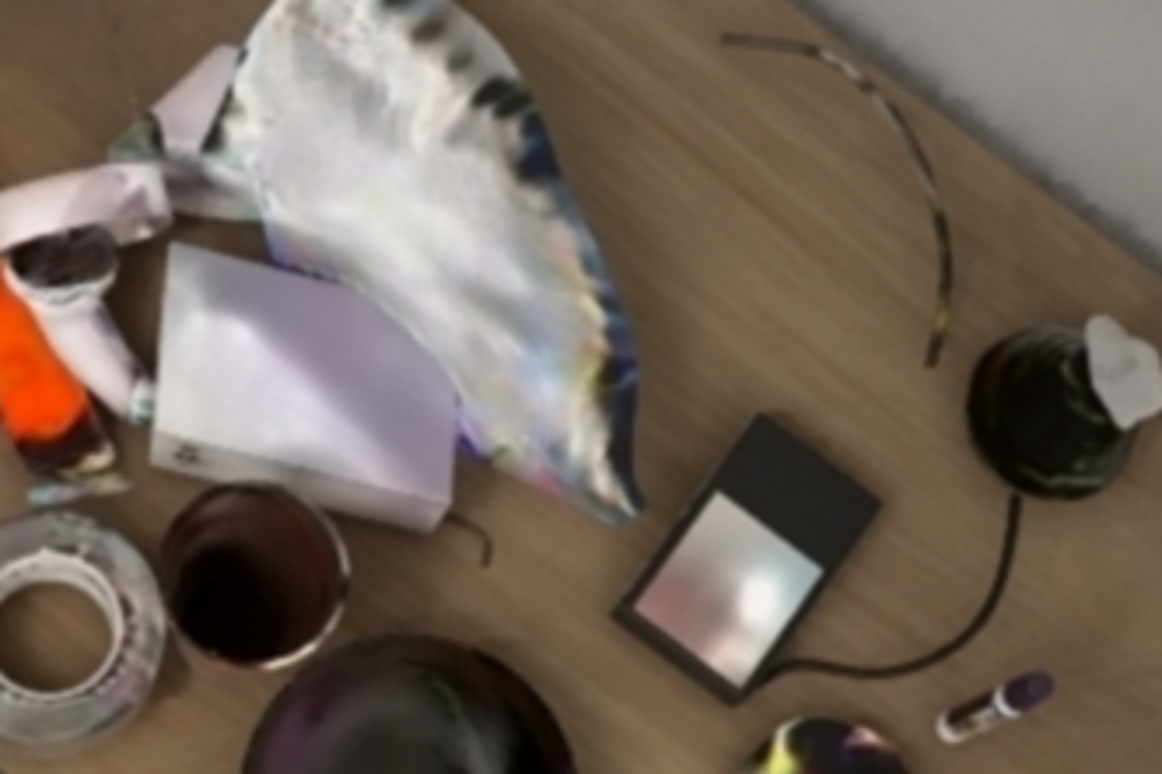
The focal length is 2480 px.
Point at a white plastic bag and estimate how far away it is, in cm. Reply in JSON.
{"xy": [474, 243], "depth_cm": 125.0}
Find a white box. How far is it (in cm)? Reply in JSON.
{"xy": [306, 418], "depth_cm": 124.8}
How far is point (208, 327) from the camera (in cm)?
125.1
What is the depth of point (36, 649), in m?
1.27
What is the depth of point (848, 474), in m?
1.35
